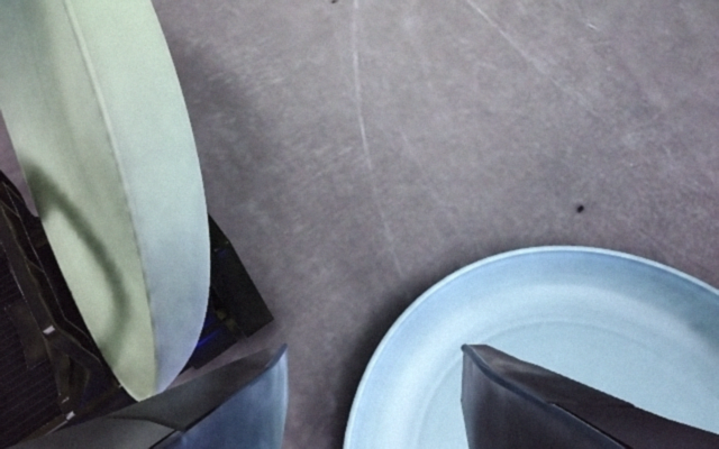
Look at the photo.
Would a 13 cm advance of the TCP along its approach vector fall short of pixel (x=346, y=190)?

Yes.

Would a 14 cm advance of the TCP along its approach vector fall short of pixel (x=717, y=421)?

No.

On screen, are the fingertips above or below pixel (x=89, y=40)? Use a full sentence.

The fingertips appear below pixel (x=89, y=40) in the picture.

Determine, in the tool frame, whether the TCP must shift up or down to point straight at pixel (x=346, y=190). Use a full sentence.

To aim directly at pixel (x=346, y=190), the end effector must shift, in its own frame, up.

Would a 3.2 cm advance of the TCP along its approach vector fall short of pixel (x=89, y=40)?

No.

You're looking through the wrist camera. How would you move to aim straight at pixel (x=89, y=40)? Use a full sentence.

Getting the TCP in line with pixel (x=89, y=40) takes 5.4 cm to the left and 6.2 cm up.

